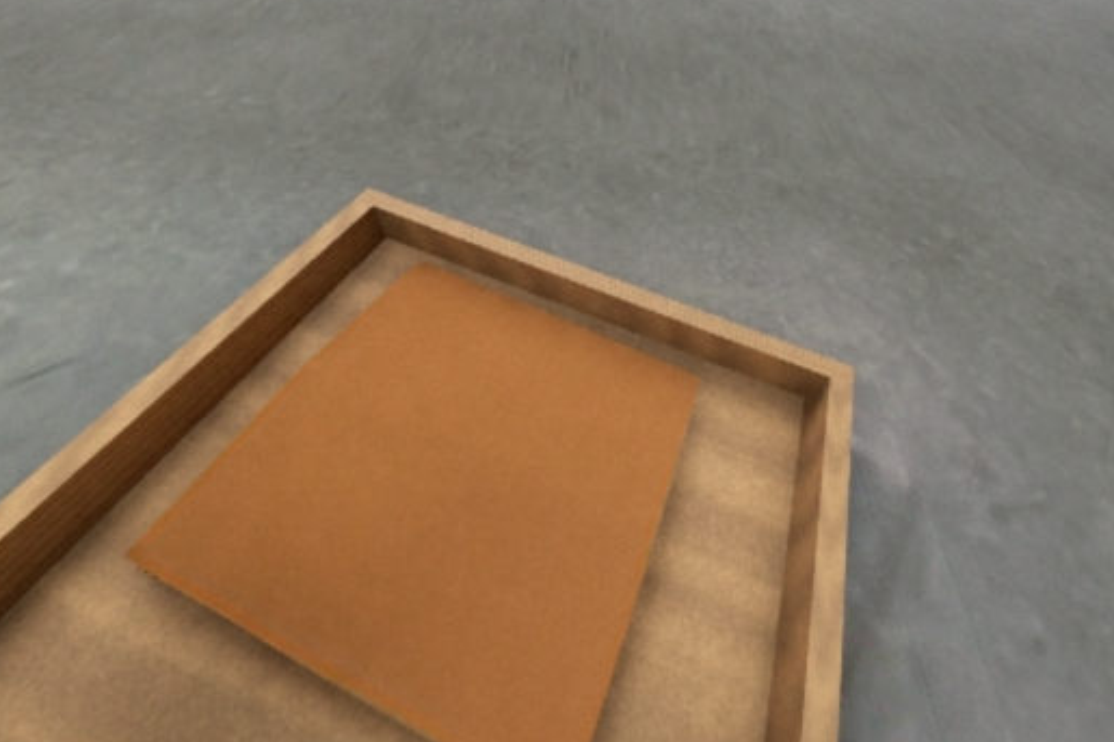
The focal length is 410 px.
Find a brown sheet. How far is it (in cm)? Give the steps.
Position in the image: (401, 500)
Endpoints: (279, 390), (635, 600)
Apparent size = sqrt((635 - 279)^2 + (600 - 390)^2) = 413 px
True size: about 12.1 cm
Distance from the camera = focal length * true size / apparent size = 410 * 12.1 / 413 = 12.0 cm
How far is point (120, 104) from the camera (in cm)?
21.8
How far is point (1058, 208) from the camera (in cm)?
26.3
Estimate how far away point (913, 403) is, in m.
0.172
